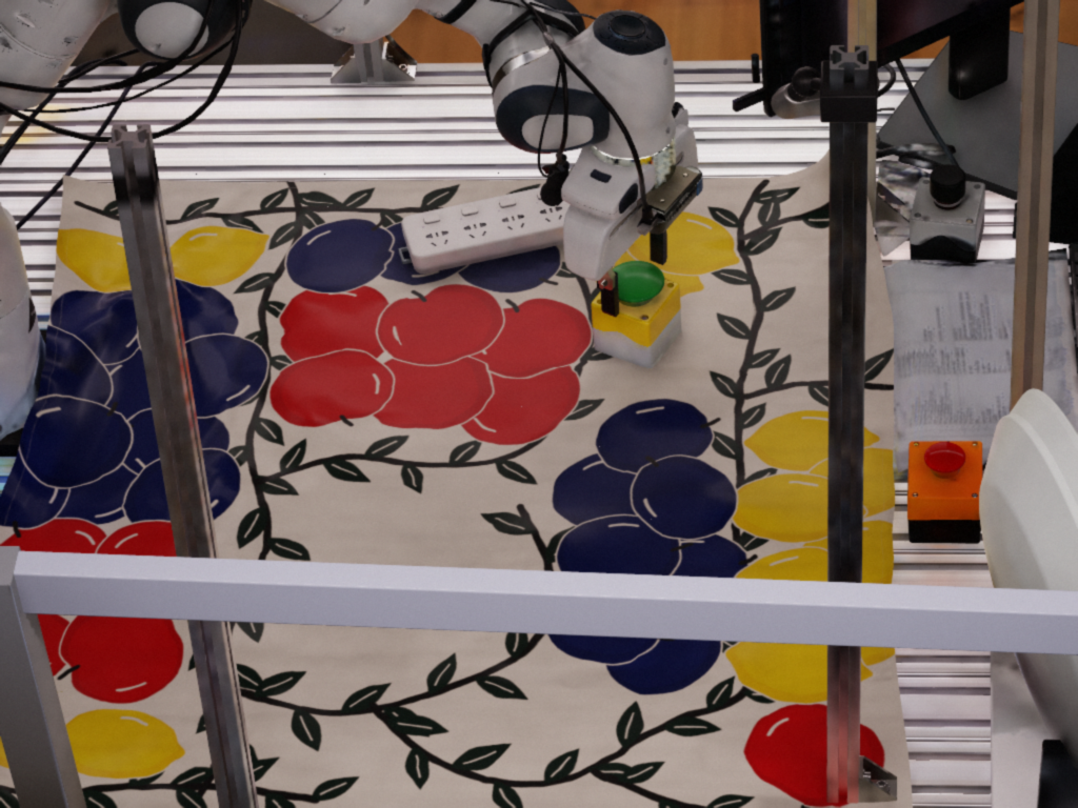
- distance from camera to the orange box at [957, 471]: 3.7 m.
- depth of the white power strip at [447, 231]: 4.1 m.
